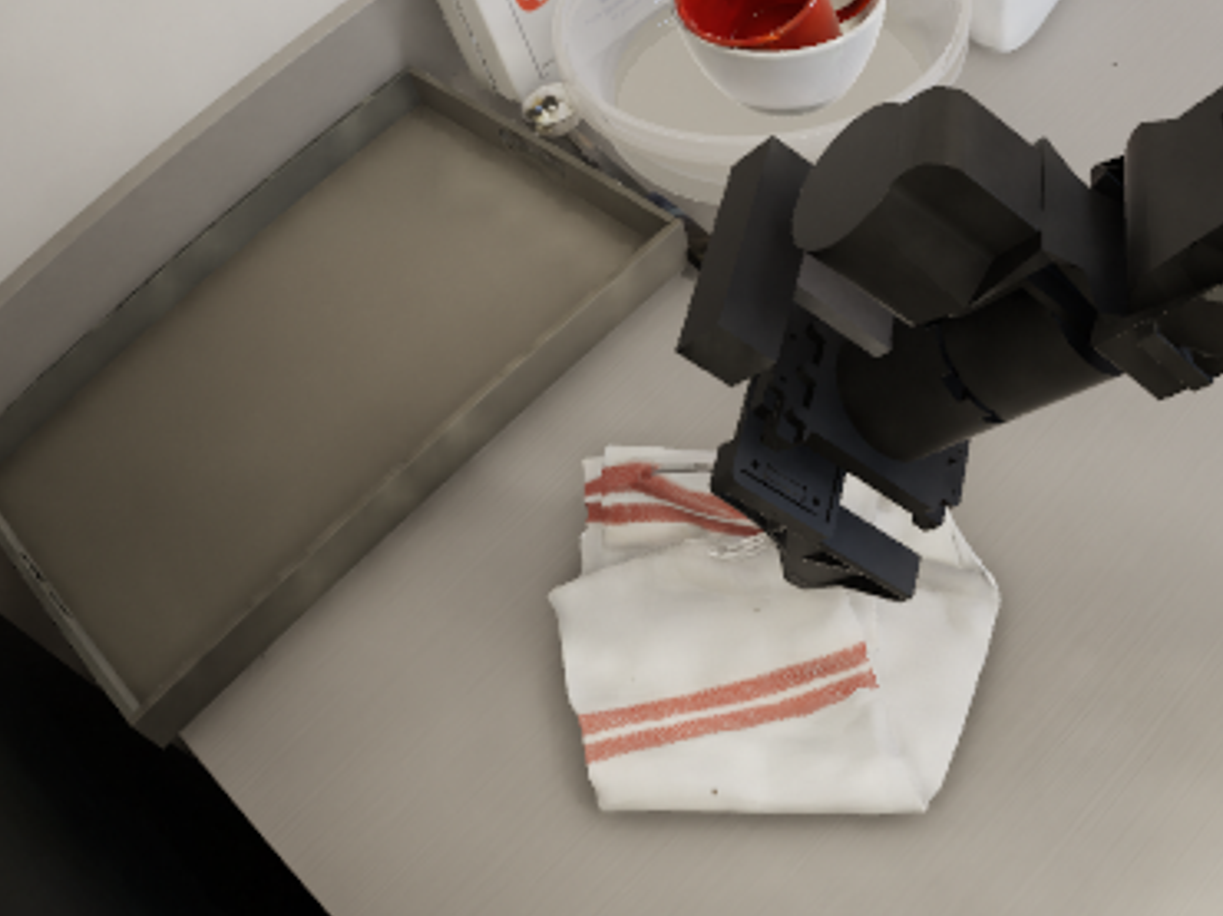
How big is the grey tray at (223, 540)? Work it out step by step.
Physical size: about 42.8 cm
Opposite edges: (47, 611), (553, 145)
Apparent size = sqrt((553 - 47)^2 + (611 - 145)^2) = 688 px
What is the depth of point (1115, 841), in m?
0.542
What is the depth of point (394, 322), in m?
0.759
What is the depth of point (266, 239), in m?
0.819
